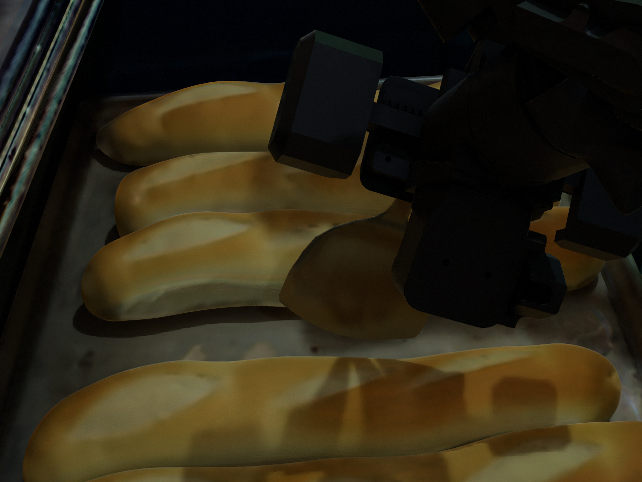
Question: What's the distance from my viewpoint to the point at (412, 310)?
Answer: roughly 58.1 centimetres

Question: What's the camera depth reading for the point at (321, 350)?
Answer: roughly 64.0 centimetres

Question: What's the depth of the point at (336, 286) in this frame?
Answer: roughly 57.2 centimetres

